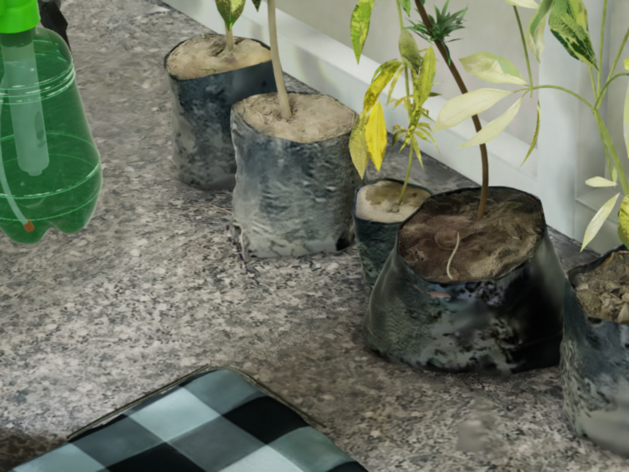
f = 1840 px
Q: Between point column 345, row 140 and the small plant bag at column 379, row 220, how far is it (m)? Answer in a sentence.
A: As the crow flies, the small plant bag at column 379, row 220 to point column 345, row 140 is 0.09 m.
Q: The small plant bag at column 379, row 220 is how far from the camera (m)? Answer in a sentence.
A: In camera coordinates, the small plant bag at column 379, row 220 has a depth of 1.49 m.
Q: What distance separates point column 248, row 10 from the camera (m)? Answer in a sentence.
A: Point column 248, row 10 sits 1.92 m from the camera.
